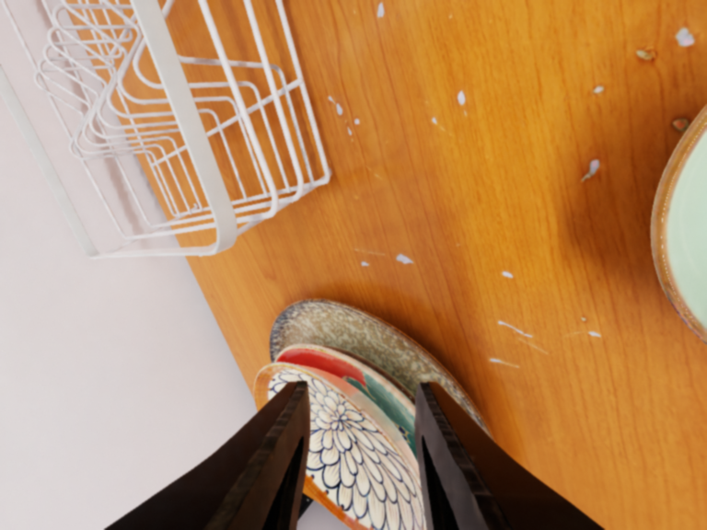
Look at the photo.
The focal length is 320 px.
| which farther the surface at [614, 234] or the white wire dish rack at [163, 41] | the surface at [614, 234] |
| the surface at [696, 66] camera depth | 12.0 centimetres |
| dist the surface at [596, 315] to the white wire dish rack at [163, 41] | 23.9 centimetres |
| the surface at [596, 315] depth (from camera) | 17.4 centimetres |
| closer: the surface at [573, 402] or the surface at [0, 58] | the surface at [573, 402] |
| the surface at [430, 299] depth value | 23.7 centimetres |
